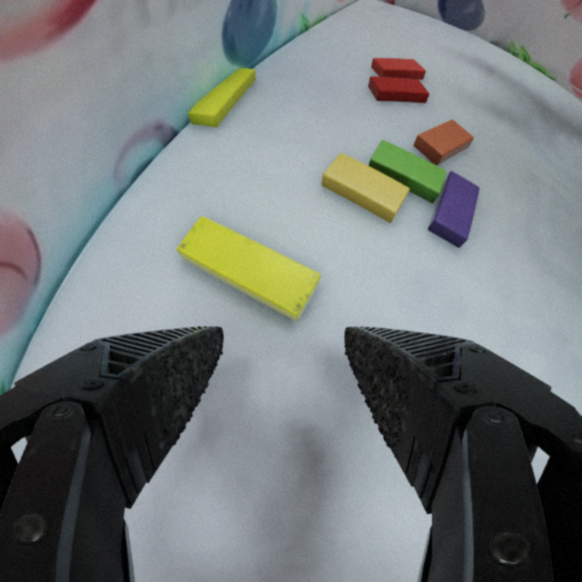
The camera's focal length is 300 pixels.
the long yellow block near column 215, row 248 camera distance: 18.8 centimetres
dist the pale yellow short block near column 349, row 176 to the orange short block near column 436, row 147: 9.2 centimetres
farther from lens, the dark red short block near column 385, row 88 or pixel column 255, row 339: the dark red short block near column 385, row 88
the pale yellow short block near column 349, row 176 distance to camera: 20.8 centimetres
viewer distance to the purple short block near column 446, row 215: 19.7 centimetres
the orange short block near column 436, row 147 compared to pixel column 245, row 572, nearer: pixel column 245, row 572
